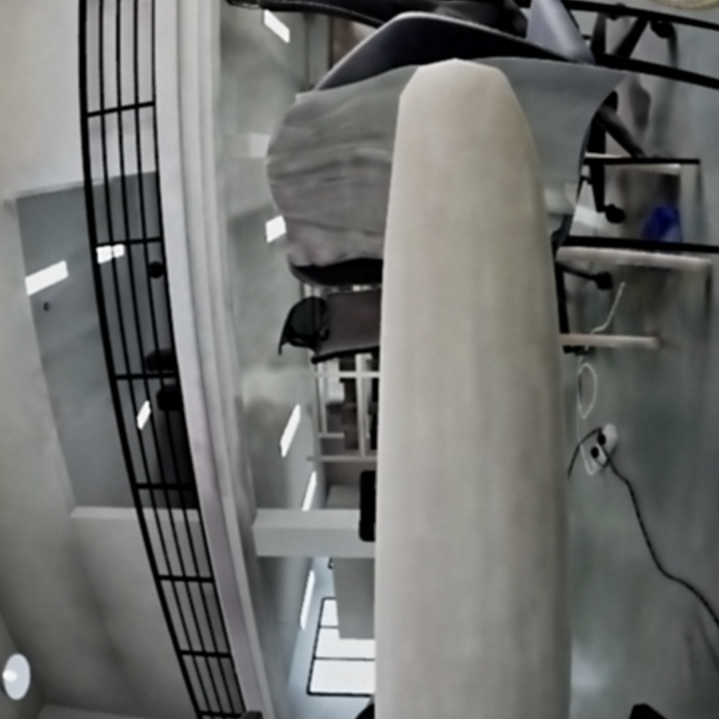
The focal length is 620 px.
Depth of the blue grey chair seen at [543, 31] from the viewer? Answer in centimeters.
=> 88cm
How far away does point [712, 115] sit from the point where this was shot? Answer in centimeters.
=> 115cm
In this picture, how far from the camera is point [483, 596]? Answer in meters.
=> 0.09m
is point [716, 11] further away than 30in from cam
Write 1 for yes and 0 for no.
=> 1
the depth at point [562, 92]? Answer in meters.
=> 0.74m
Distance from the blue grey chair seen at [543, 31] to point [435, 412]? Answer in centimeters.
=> 99cm
